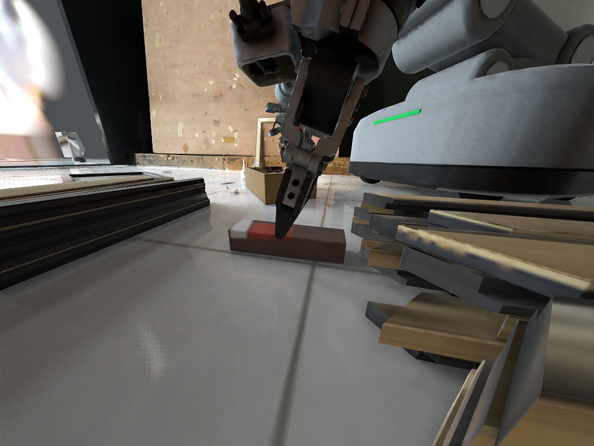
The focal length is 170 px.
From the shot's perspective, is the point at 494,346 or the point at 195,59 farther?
the point at 195,59

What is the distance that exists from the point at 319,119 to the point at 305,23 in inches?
2.21

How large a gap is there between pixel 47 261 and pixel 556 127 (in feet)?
2.156

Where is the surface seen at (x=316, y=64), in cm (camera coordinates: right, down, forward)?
(1.0, -8.3, 9.0)

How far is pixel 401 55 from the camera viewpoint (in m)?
0.485

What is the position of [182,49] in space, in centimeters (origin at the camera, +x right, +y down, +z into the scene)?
(-81.4, -123.0, 122.2)

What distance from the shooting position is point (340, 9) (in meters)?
0.091

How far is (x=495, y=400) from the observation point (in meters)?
0.031

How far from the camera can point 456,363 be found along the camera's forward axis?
76mm

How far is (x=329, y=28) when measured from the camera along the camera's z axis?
0.323ft

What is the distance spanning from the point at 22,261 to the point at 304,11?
260mm

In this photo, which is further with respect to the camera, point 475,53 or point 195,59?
point 195,59

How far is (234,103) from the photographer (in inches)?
46.55

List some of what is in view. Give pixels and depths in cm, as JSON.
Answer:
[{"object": "beige frame strip", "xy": [567, 274], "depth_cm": 5.4}, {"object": "long frame moulding", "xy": [22, 234], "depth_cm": 13.0}]

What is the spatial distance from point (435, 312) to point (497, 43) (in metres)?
0.707

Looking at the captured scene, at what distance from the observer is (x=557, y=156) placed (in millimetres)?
286

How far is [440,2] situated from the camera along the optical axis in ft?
1.171

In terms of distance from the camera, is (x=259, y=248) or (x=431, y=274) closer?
(x=431, y=274)
